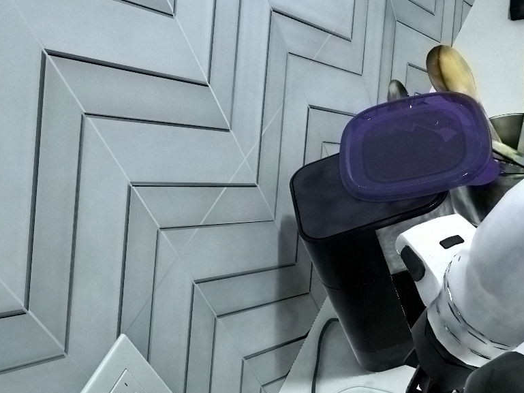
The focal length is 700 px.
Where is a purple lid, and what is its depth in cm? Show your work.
Location: (425, 162)
Edges: (339, 160), (490, 132)
Size in the image = √((490 − 339)² + (160 − 132)²) = 154 px
Actual size ≈ 17.0 cm
Depth = focal length × actual size ÷ size in the image = 700 × 17.0 ÷ 154 = 77.3 cm
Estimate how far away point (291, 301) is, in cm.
93.1
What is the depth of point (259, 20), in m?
0.816
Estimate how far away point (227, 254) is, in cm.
80.1
